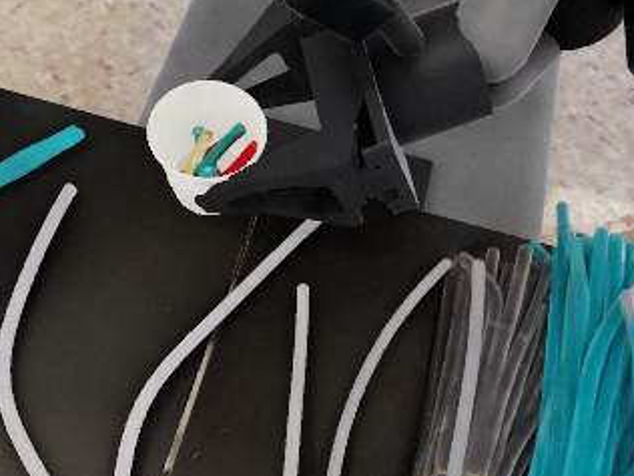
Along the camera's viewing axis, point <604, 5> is 32.1 cm out.
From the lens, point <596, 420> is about 29.2 cm away.
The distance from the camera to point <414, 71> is 31.4 cm.
